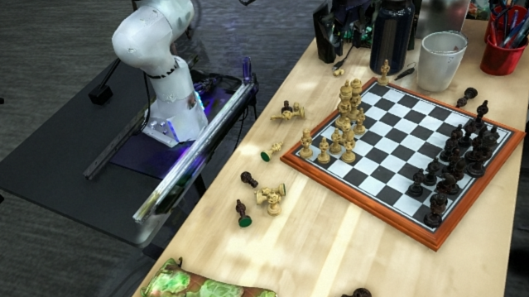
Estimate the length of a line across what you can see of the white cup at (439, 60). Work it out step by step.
Actual span ≈ 9.4 cm
Endpoints: (419, 52), (457, 67)
Span in the image = √((457 - 419)² + (67 - 52)²) = 41 px
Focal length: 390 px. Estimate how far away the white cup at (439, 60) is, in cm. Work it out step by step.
Distance = focal length · actual span / span in the image = 390 · 9.4 / 41 = 89.4 cm
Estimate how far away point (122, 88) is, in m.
1.465
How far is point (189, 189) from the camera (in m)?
1.368
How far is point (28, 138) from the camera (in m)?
1.352
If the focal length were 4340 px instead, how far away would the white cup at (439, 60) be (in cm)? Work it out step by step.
Distance = focal length · actual span / span in the image = 4340 · 9.4 / 41 = 995.0 cm
